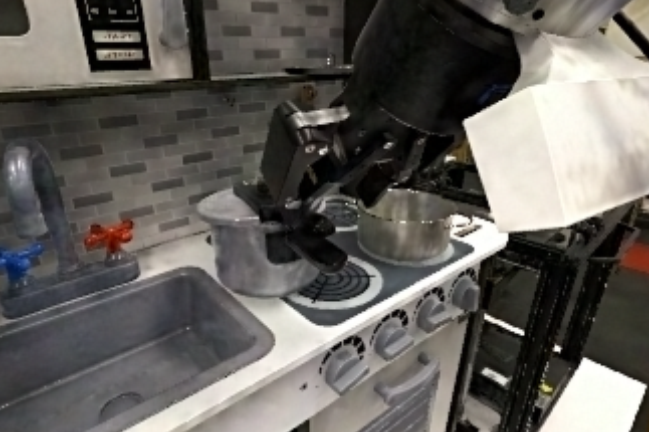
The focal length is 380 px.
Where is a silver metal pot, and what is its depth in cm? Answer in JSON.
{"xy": [410, 216], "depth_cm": 52.9}
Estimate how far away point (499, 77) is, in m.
0.151
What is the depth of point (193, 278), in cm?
42.9
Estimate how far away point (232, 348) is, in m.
0.375
